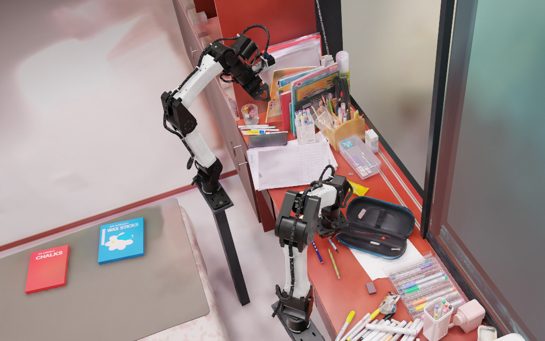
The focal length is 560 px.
Query: Point x=385, y=122: less than 7 meters from camera? Return a boolean.
Result: true
Query: The zip pencil case located at x=367, y=219: less than 3 meters from camera? Return a boolean.
Result: true
Query: The red box located at x=53, y=270: less than 3 meters from camera? Return a boolean.
Result: true
Query: The clear plastic storage box located at x=360, y=161: less than 2.7 meters from camera? Return a boolean.
Result: true
Query: Point x=288, y=285: less than 1.2 meters from camera? Return a boolean.
Result: false
Query: Point x=64, y=216: less than 7 meters from camera? Return a boolean.
Result: true
